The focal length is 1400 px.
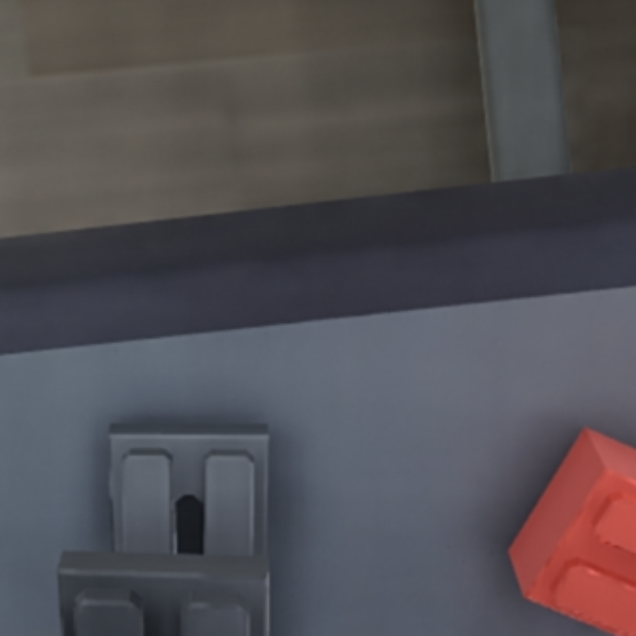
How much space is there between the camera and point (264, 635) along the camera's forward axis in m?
0.106

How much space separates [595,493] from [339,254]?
1.31 inches

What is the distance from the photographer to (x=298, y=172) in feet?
2.540

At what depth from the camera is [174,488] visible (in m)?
0.139

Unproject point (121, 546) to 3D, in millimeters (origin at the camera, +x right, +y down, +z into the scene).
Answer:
(-20, 23, 142)

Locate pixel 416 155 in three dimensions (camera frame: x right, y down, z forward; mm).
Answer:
(54, -89, 774)

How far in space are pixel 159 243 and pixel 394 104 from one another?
0.630 m

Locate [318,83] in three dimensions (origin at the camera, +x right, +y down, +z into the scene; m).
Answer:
(0.000, -0.125, 0.757)

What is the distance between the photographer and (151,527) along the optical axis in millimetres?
139

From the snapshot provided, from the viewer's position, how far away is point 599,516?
0.440ft

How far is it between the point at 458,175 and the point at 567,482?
64.8 centimetres

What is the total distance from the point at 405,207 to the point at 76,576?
0.061 metres

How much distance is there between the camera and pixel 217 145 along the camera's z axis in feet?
2.516

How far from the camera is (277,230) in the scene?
0.146 metres

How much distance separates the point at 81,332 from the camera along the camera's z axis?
0.450ft

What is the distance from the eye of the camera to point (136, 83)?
0.752m
